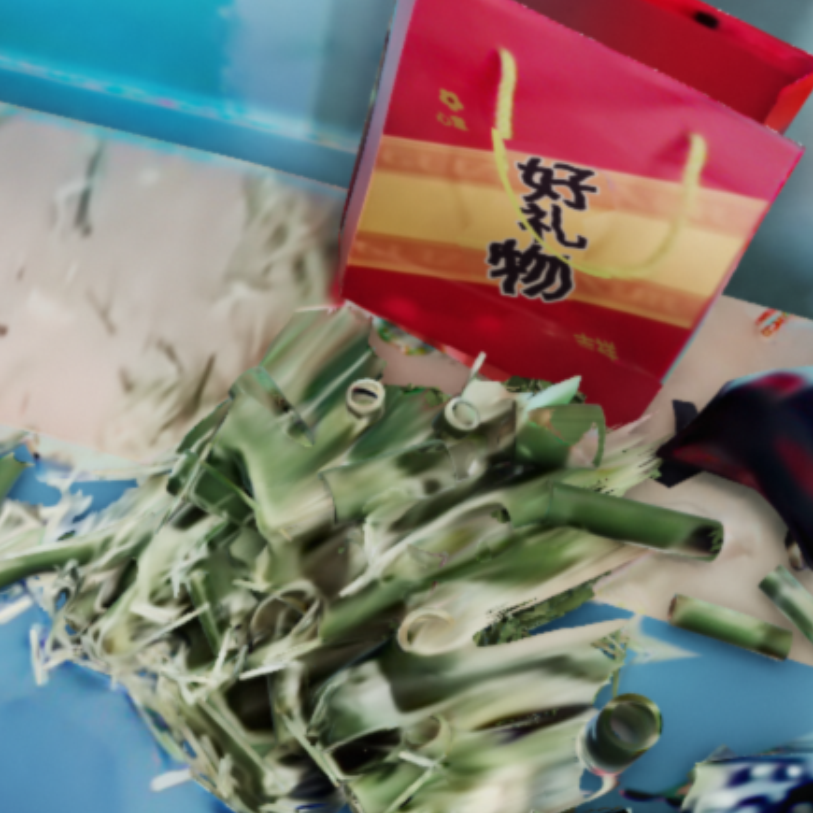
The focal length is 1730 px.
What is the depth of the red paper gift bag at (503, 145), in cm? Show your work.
True size ≈ 21.0 cm
Endpoints: (373, 82), (740, 260)
Apparent size = √((740 − 373)² + (260 − 82)²) = 408 px
Depth = focal length × true size / apparent size = 1730 × 21.0 / 408 = 89.0 cm
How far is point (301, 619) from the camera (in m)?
0.895
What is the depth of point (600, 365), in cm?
96.4
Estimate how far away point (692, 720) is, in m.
0.930
